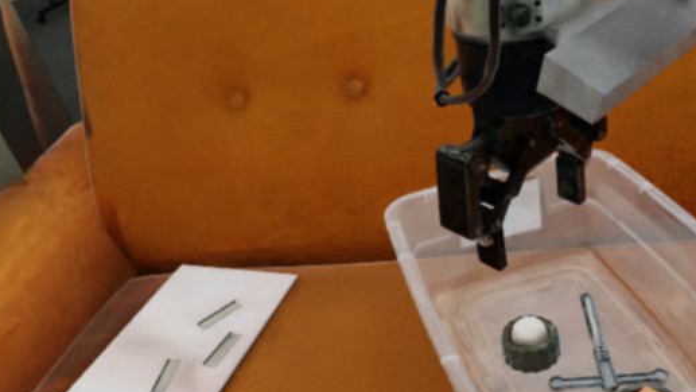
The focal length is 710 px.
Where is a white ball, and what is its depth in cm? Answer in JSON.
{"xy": [531, 337], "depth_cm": 72.0}
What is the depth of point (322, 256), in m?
1.021
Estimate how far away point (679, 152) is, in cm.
84.9
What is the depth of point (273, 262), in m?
1.038
